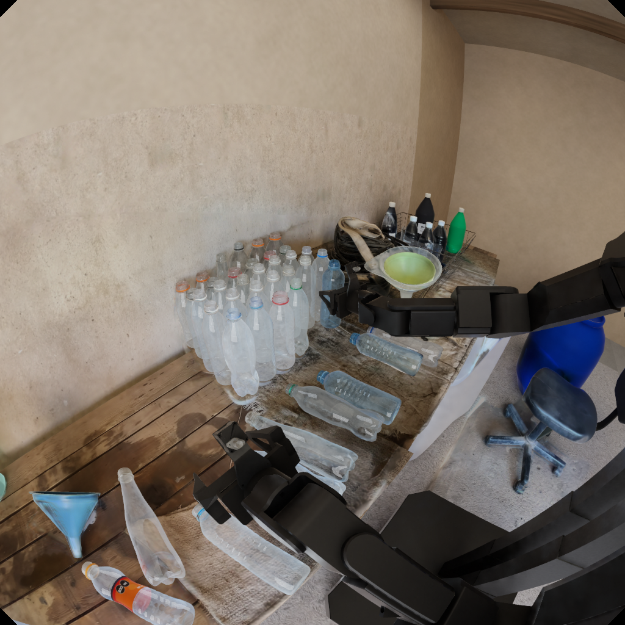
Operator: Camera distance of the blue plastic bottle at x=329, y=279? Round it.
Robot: approx. 75 centimetres
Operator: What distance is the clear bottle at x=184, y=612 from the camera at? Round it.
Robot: approx. 24 centimetres
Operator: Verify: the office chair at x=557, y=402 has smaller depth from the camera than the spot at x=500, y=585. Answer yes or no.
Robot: no
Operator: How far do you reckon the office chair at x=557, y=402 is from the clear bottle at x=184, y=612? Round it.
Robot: approx. 151 centimetres
